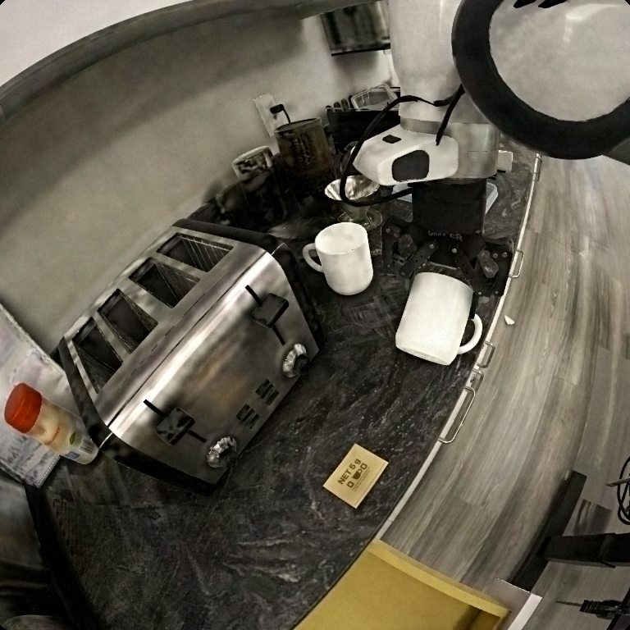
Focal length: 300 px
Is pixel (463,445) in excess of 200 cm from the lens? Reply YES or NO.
NO
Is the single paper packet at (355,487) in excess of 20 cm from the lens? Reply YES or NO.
YES
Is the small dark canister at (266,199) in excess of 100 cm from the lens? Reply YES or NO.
NO
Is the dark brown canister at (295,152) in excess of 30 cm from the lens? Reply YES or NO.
YES
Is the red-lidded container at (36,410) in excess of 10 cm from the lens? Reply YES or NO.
YES
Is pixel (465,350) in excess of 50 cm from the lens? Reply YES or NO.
NO
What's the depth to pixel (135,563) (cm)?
27 cm
